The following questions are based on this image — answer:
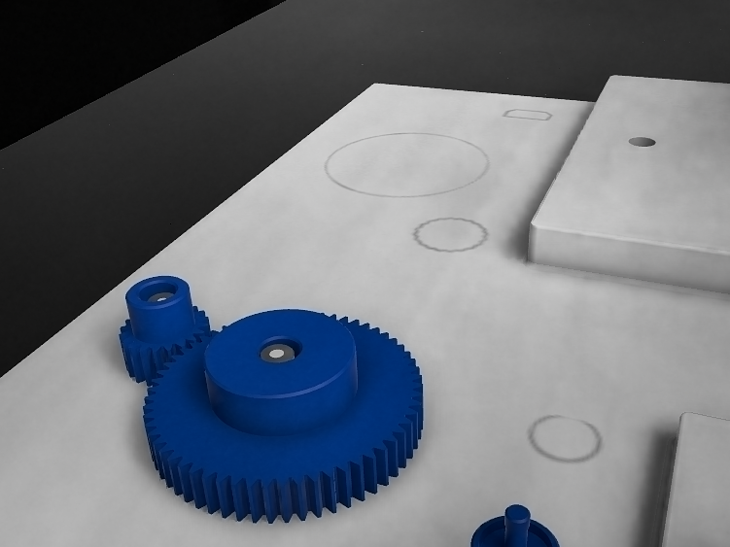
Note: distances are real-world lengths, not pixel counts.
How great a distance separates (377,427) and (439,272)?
83mm

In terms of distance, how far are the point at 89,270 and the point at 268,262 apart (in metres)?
0.06

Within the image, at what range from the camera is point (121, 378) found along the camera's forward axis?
21.2 cm

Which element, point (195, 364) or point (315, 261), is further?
point (315, 261)

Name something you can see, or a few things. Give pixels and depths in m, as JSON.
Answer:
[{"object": "blue large disc", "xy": [279, 437], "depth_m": 0.175}]

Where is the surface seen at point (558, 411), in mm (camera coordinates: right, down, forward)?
(45, 32, 194)

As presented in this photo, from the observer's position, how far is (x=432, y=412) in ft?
0.64

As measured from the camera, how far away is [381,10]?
0.57 m

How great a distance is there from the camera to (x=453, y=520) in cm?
16.7

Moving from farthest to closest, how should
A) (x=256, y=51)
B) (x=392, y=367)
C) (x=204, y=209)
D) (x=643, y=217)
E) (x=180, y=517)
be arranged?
(x=256, y=51) → (x=204, y=209) → (x=643, y=217) → (x=392, y=367) → (x=180, y=517)

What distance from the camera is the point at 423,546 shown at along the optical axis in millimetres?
161

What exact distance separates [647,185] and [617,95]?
0.09 meters

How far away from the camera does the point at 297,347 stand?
188 millimetres

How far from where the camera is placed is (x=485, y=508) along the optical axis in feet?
0.55

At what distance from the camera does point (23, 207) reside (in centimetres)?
31.9

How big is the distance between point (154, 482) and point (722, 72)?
1.188 ft

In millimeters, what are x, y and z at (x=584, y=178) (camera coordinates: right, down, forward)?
(71, -31, 271)

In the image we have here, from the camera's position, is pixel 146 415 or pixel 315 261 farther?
pixel 315 261
